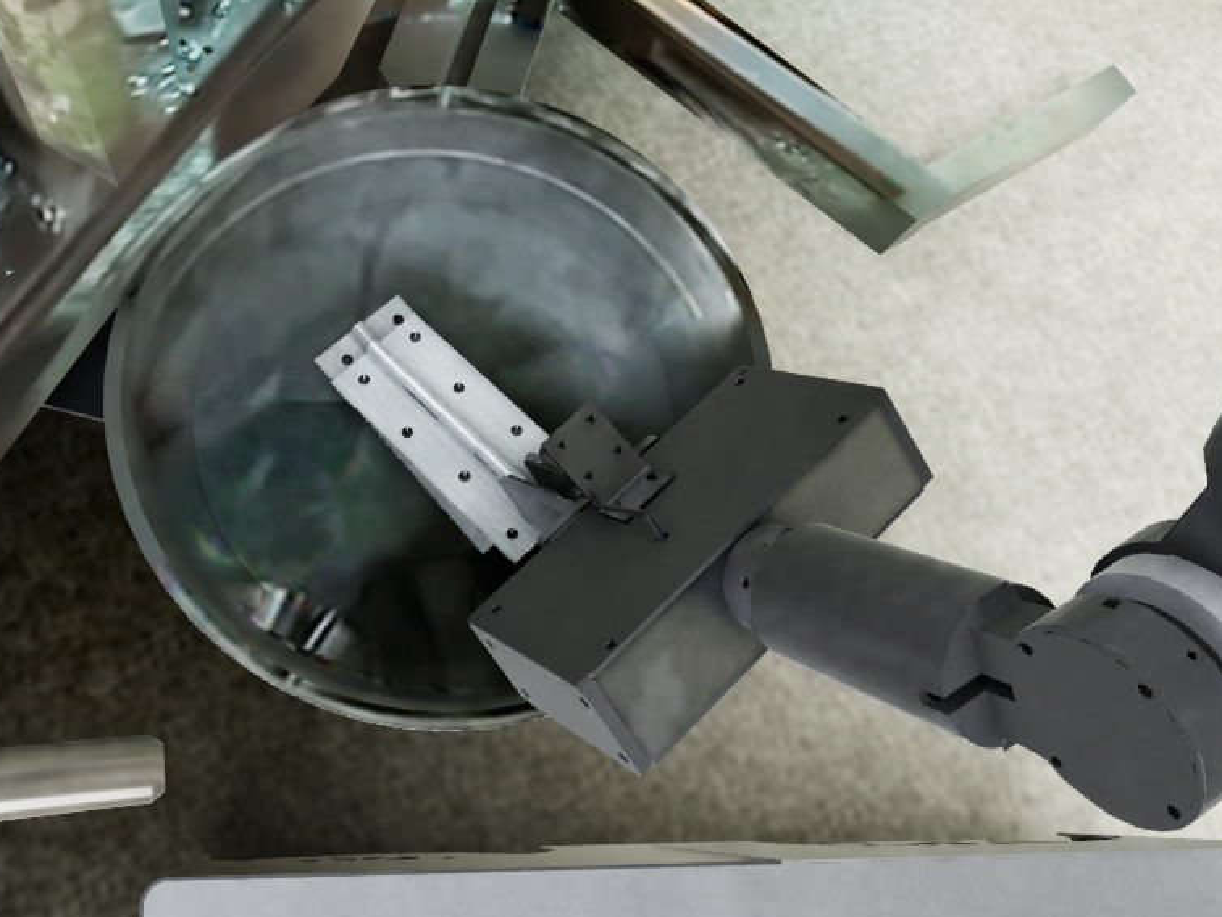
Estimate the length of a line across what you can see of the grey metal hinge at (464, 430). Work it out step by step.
Actual span ≈ 5.6 cm
Endpoints: (423, 474), (501, 393)
Span in pixels = √((501 − 423)² + (474 − 393)²) = 112 px
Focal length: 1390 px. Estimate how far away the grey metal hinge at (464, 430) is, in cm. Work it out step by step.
Depth = focal length × actual span ÷ span in pixels = 1390 × 5.6 ÷ 112 = 69.5 cm
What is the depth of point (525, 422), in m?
0.66
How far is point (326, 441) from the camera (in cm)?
69.3
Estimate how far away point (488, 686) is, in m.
0.63
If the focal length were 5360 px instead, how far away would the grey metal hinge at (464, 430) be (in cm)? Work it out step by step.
Depth = focal length × actual span ÷ span in pixels = 5360 × 5.6 ÷ 112 = 268.0 cm
